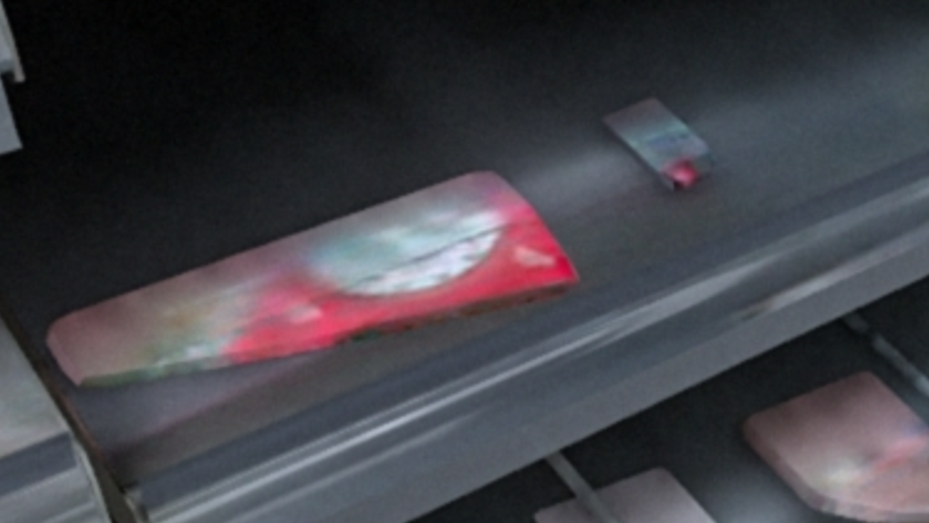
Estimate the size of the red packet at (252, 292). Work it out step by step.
Physical size ≈ 23.7 cm
Opposite edges: (47, 338), (547, 227)
Size in pixels = √((547 − 47)² + (338 − 227)²) = 512 px
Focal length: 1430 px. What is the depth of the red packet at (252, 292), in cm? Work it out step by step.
Distance = focal length × physical size / size in pixels = 1430 × 23.7 / 512 = 66.2 cm
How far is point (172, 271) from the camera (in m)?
0.664
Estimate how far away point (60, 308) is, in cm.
64.0
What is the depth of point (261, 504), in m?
0.597
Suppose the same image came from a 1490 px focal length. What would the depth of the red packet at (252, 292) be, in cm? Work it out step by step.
Distance = focal length × physical size / size in pixels = 1490 × 23.7 / 512 = 69.0 cm
